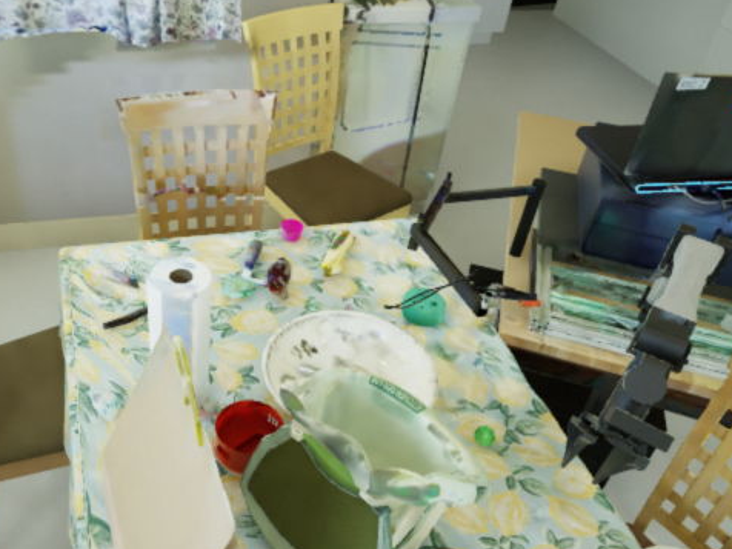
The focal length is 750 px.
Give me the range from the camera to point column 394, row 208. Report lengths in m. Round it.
about 2.6 meters

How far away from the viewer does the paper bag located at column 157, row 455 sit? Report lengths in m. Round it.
about 1.0 meters

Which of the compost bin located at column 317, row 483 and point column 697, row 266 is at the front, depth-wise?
the compost bin located at column 317, row 483

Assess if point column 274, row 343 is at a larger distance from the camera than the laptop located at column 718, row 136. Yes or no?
no

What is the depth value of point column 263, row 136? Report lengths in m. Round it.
about 2.0 meters

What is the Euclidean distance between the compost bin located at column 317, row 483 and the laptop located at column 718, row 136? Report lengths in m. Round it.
about 1.3 meters

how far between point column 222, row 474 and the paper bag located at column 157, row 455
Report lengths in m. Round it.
about 0.3 meters

